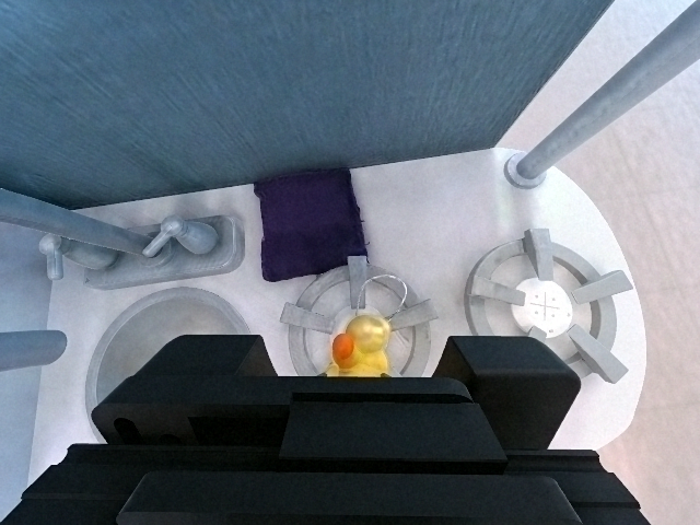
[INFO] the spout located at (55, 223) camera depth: 0.144 m
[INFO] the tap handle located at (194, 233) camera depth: 0.201 m
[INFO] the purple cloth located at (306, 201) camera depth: 0.241 m
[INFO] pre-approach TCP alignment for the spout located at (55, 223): left: 0.185 m; up: 0.093 m
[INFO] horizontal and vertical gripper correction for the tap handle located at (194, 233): left: 0.138 m; up: 0.071 m
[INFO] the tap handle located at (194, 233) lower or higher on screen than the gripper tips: higher
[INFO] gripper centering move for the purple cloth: left: 0.048 m; up: 0.090 m
